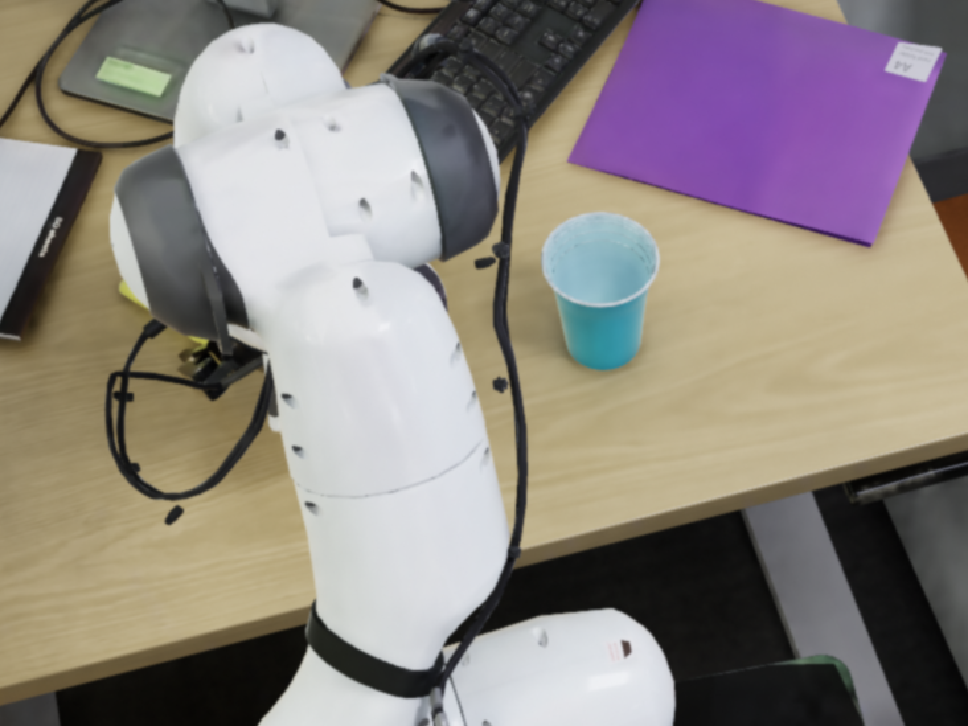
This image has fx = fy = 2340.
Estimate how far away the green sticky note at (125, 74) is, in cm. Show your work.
Real size ≈ 6.6 cm
Edge pixels: (100, 67), (165, 86)
Size in the image = √((165 − 100)² + (86 − 67)²) = 68 px
Depth = focal length × real size ÷ size in the image = 2340 × 6.6 ÷ 68 = 227.1 cm
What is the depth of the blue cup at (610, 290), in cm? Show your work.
Real size ≈ 13.3 cm
Edge pixels: (585, 214), (632, 358)
Size in the image = √((632 − 585)² + (358 − 214)²) = 151 px
Depth = focal length × real size ÷ size in the image = 2340 × 13.3 ÷ 151 = 206.1 cm
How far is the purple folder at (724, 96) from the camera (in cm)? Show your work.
Real size ≈ 28.7 cm
Edge pixels: (613, 65), (909, 149)
Size in the image = √((909 − 613)² + (149 − 65)²) = 308 px
Depth = focal length × real size ÷ size in the image = 2340 × 28.7 ÷ 308 = 218.0 cm
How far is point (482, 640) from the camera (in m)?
1.367
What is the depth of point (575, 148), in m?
2.116
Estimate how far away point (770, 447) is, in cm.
194.0
